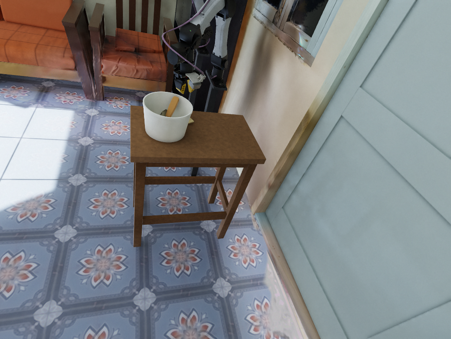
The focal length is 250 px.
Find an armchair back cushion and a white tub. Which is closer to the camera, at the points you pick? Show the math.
Armchair back cushion: pixel (135, 40), depth ≈ 243.2 cm
White tub: pixel (177, 124), depth ≈ 100.1 cm
Compare the depths: 100.1 < 243.2
Closer: white tub
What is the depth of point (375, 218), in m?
1.02
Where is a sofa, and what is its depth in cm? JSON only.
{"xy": [76, 28], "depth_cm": 191.7}
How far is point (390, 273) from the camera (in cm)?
96.1
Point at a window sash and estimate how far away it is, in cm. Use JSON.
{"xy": [312, 15], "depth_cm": 135.1}
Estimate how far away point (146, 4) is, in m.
2.44
